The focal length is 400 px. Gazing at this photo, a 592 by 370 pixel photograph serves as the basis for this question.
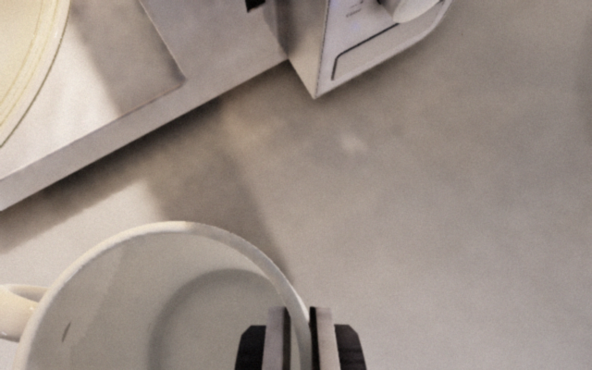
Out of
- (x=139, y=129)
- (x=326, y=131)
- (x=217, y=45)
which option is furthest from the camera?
(x=326, y=131)

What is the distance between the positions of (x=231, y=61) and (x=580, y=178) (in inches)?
7.91

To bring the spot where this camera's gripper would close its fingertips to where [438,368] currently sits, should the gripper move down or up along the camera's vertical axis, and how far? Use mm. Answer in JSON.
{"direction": "down", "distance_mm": 50}

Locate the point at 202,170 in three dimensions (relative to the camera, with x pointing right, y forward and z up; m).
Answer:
(-0.052, 0.226, 0.008)

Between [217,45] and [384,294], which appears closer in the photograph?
[217,45]

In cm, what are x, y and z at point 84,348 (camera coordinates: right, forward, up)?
(-7.0, 13.4, -5.4)

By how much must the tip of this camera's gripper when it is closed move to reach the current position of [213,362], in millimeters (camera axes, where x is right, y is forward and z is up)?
(-40, 65, -37)

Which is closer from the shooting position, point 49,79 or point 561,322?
point 49,79

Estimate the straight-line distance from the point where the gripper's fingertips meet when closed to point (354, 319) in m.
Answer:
0.098

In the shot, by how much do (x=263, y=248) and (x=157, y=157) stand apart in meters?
0.078

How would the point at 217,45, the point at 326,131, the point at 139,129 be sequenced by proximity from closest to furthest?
the point at 217,45, the point at 139,129, the point at 326,131

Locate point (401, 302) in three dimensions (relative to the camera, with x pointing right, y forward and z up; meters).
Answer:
(0.056, 0.214, -0.062)

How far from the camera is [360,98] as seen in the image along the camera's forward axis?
23.4 centimetres

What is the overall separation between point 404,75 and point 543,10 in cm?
9.6

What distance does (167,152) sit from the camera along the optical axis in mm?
228

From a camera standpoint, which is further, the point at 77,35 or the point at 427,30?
the point at 427,30

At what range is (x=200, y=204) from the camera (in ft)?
0.729

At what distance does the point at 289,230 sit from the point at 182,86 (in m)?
0.092

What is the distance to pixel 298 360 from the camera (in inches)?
7.29

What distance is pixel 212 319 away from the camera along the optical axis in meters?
0.193

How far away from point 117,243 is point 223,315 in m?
0.092

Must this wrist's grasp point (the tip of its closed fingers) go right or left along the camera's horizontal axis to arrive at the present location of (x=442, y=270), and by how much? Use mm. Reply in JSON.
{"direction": "right", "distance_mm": 77}

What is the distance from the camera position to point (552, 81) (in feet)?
0.775

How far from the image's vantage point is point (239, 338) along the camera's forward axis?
0.623 feet

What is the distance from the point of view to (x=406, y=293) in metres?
0.215

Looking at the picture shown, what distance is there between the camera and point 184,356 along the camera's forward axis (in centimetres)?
18.8

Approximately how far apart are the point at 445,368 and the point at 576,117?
0.160 m
